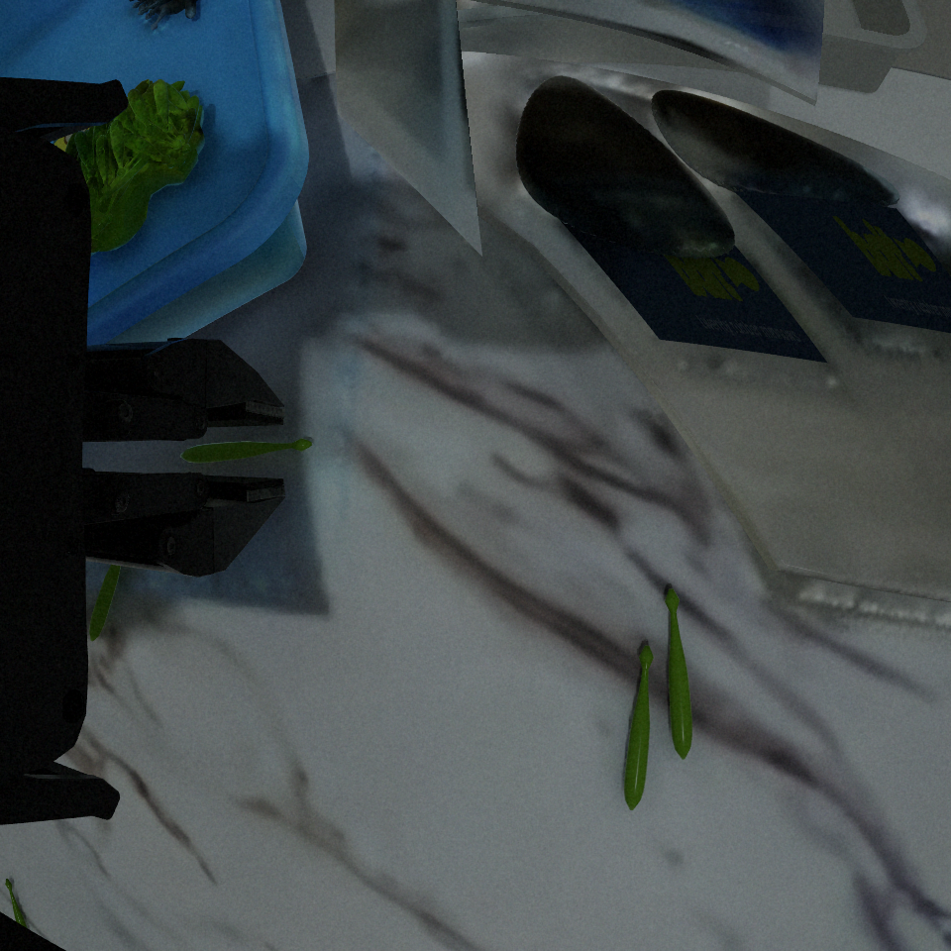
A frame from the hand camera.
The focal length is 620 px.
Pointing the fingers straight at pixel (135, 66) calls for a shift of 95mm left and 175mm up.
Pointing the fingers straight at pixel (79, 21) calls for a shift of 162mm left and 239mm up.
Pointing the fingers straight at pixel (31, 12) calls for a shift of 198mm left and 255mm up.
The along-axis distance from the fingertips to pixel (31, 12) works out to 28mm.
